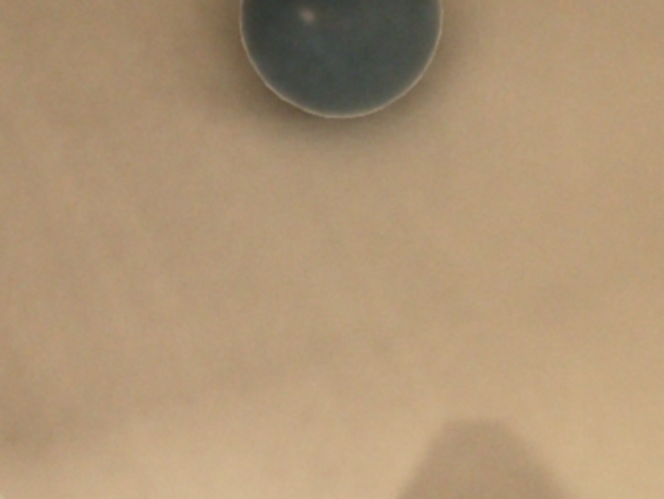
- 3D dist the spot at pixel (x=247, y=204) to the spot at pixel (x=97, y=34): 4.3cm
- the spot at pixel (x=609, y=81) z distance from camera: 20.7cm
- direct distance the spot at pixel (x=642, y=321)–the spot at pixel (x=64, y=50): 11.0cm
